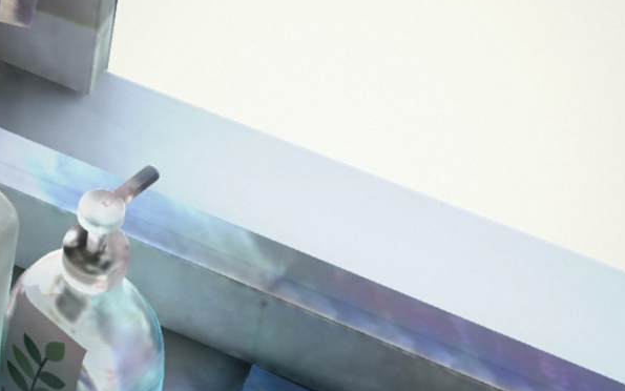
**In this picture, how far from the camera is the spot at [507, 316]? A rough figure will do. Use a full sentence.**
The camera's distance to the spot at [507, 316] comes out to 120 cm.

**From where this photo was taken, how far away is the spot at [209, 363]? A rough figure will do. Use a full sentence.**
The camera sees the spot at [209, 363] at a depth of 116 cm.

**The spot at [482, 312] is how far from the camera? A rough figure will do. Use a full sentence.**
From the lens, the spot at [482, 312] is about 120 cm away.

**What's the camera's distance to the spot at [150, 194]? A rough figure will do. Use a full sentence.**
The spot at [150, 194] sits 115 cm from the camera.

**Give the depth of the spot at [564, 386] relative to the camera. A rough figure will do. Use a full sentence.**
Measured from the camera, the spot at [564, 386] is 112 cm away.

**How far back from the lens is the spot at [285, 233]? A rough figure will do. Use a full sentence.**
By my estimate, the spot at [285, 233] is 121 cm from the camera.

